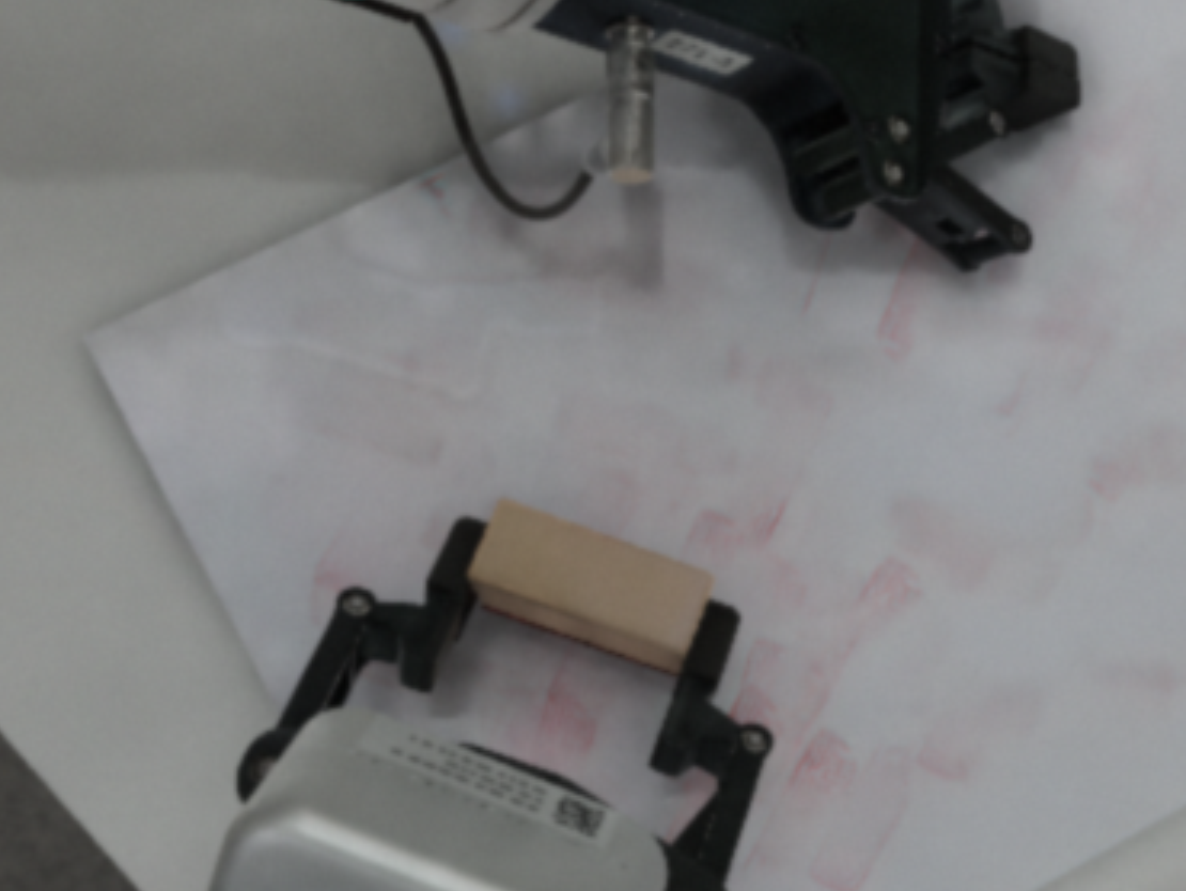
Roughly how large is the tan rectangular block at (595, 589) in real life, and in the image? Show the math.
Actual size ≈ 4.5 cm
Endpoints: (478, 547), (698, 627)
Size in the image = √((698 − 478)² + (627 − 547)²) = 234 px
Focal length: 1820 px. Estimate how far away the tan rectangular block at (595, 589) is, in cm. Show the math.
Distance from the camera = focal length × actual size / size in the image = 1820 × 4.5 / 234 = 35.0 cm
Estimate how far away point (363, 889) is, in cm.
17.6
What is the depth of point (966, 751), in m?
0.415
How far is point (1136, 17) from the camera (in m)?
0.440
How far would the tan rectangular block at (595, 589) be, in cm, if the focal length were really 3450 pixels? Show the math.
Distance from the camera = focal length × actual size / size in the image = 3450 × 4.5 / 234 = 66.3 cm
